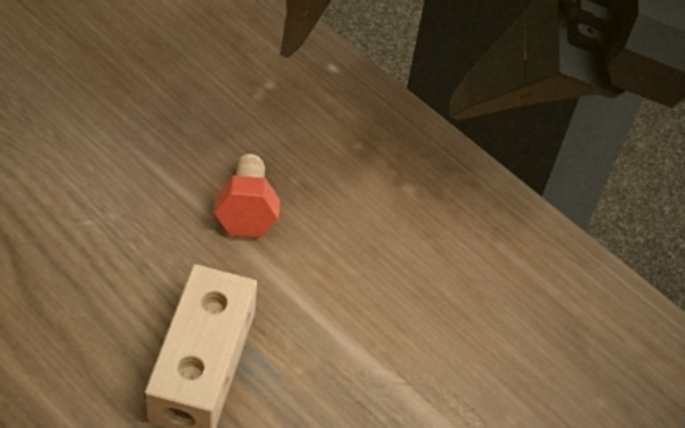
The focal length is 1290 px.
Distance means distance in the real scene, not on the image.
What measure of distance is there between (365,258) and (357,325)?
0.109 ft

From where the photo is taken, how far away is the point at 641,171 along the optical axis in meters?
1.550

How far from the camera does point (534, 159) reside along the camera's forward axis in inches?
38.56

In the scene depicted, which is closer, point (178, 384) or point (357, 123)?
point (178, 384)

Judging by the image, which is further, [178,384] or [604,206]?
[604,206]

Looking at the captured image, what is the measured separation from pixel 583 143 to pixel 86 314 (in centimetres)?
56.4

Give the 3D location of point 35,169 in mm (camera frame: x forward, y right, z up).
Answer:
(564, -134, 20)

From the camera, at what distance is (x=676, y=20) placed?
0.448m

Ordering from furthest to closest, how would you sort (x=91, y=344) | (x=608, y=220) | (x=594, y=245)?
(x=608, y=220) → (x=594, y=245) → (x=91, y=344)

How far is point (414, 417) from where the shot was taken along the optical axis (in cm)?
51.3

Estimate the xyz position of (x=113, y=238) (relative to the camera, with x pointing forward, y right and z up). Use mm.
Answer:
(548, -97, -10)

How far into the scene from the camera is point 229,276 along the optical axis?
51.1 centimetres

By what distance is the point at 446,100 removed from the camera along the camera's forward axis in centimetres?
101.2

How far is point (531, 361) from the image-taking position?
532 millimetres

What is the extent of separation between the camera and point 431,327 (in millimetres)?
537

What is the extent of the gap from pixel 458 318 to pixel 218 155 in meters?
0.130

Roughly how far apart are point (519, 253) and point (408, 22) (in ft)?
3.684

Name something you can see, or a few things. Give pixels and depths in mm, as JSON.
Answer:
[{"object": "red screw", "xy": [237, 207], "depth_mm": 539}, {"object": "wooden block", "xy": [217, 345], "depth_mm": 494}]
